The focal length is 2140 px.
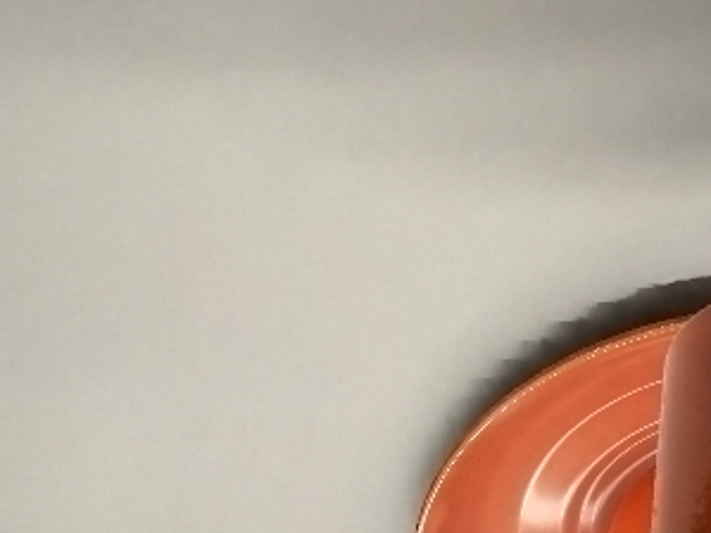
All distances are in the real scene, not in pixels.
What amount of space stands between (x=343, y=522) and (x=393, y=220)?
6.0 centimetres

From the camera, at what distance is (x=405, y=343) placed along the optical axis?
303 mm

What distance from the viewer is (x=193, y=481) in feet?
1.054

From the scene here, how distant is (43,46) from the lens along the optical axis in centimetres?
27.0

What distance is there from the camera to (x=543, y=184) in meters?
0.284

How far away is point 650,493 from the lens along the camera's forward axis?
30.5cm

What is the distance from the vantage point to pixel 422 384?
0.309 m

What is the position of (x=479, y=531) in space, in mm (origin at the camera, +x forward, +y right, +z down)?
(321, 19, 40)

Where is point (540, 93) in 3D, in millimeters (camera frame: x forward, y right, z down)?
(275, 24, -22)

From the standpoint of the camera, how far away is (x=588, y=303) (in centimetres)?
29.8

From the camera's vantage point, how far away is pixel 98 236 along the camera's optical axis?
11.42 inches

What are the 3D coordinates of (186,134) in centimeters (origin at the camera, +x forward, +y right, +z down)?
(27.9, -2.2, -1.7)

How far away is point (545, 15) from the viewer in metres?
0.267

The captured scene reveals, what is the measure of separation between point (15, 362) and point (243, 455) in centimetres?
3.7

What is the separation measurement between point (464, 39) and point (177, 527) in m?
0.099
